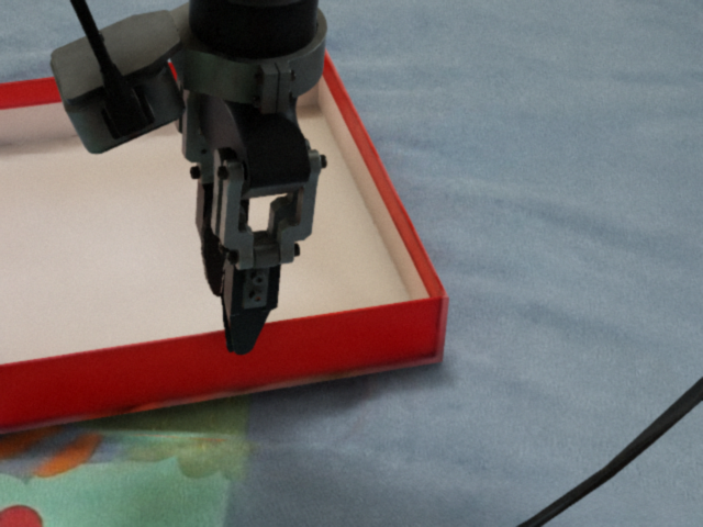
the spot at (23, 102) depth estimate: 1077mm
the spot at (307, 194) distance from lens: 852mm
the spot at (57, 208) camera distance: 1055mm
